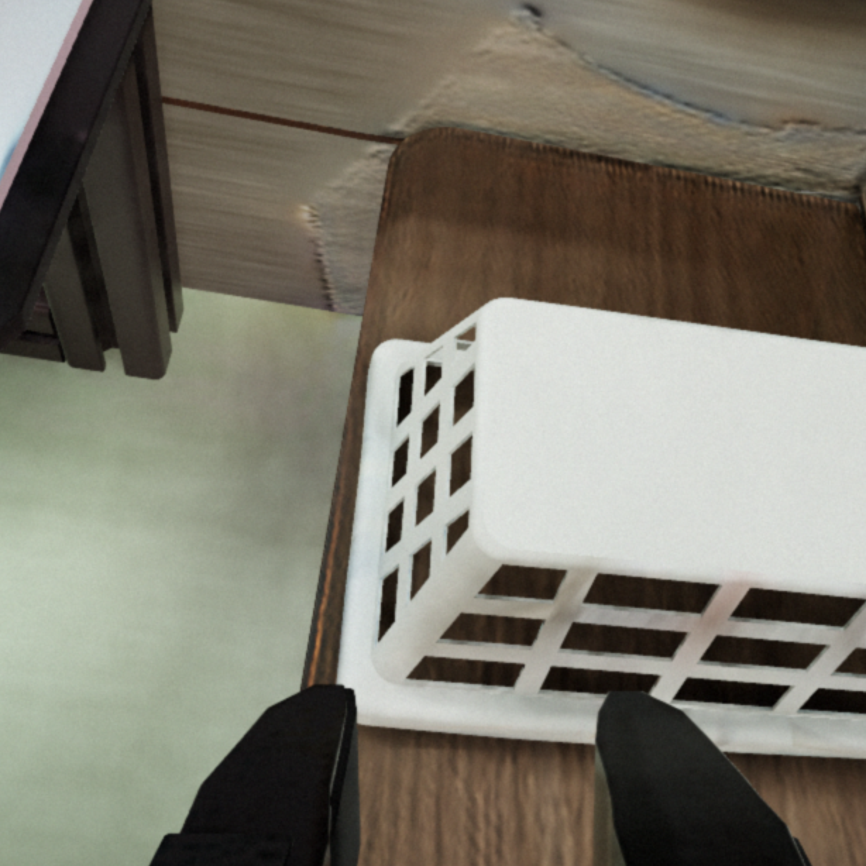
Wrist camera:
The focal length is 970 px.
1. How far ahead of your fingertips is the white plastic basket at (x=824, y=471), counting only the way the gripper faces? No need to be exact. Don't use digits.
three inches
2. As seen by the hand camera, should the hand move up or down to line up on the white plastic basket?
up
3. how far the spot at (x=274, y=617) from gripper fingers
No need to be exact. Don't use digits.
nine inches
